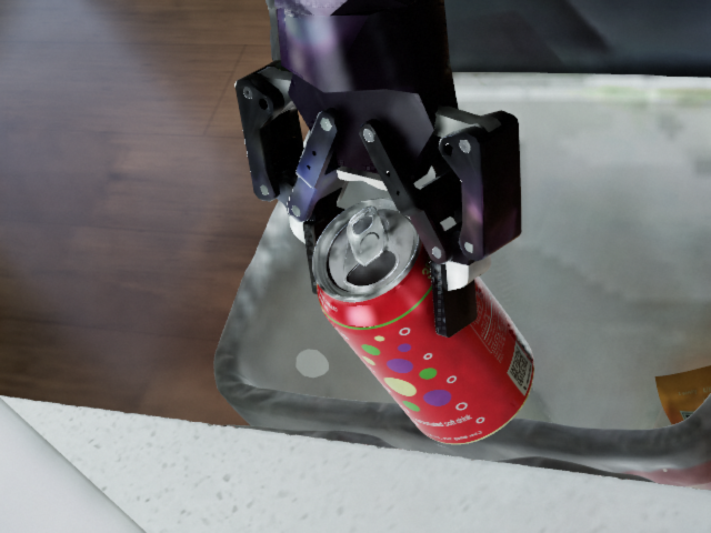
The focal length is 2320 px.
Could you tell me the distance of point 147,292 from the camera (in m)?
2.627

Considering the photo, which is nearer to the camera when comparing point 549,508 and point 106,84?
point 549,508

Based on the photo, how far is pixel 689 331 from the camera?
1.667 m

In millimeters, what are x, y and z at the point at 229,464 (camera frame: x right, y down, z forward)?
(-65, 102, 1193)

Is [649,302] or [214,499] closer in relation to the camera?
[214,499]

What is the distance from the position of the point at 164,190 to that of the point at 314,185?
67.07 inches

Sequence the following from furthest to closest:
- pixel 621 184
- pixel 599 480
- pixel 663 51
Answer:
pixel 621 184 > pixel 663 51 > pixel 599 480

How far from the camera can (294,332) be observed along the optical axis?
62.68 inches

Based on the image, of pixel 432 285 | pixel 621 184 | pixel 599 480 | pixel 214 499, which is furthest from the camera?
pixel 621 184

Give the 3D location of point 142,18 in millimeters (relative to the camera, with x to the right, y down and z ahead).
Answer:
(-267, -311, 2905)

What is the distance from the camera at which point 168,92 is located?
280.3 centimetres

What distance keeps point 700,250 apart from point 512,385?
0.563m

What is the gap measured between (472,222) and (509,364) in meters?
0.116

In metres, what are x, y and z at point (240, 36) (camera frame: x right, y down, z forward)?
(-0.139, -0.279, 2.802)

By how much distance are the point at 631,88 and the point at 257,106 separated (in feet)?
1.722

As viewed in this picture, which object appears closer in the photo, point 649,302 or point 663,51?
point 663,51

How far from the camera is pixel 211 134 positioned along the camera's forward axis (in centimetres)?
272.6

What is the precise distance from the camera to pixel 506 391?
106.3 cm

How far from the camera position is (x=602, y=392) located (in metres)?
1.763

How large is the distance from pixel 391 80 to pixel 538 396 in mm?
857

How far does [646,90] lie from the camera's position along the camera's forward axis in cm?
149.5

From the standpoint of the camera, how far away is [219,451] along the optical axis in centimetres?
120.1

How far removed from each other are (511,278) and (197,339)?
90.1 centimetres
